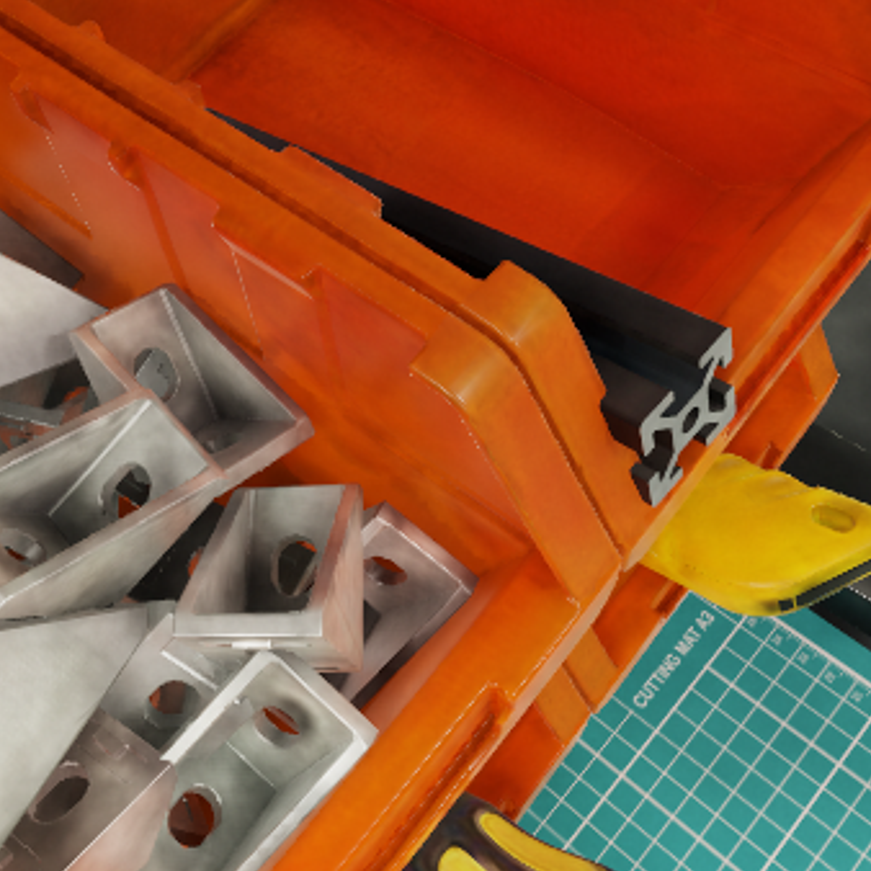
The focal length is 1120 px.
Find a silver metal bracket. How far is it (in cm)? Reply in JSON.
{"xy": [233, 617], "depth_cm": 14.3}
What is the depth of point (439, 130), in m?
0.249
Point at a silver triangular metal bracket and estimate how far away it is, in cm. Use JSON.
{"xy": [76, 563], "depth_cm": 14.8}
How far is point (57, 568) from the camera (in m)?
0.146
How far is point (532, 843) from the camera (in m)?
0.208
